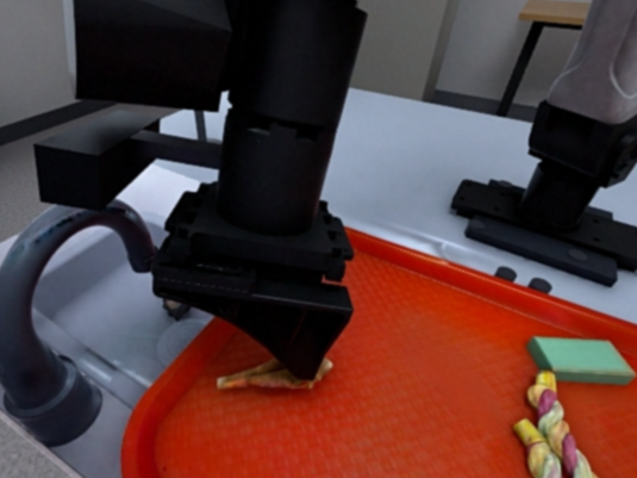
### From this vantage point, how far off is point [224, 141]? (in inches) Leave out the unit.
7

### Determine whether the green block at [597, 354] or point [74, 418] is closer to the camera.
point [74, 418]

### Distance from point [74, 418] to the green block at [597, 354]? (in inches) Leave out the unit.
15

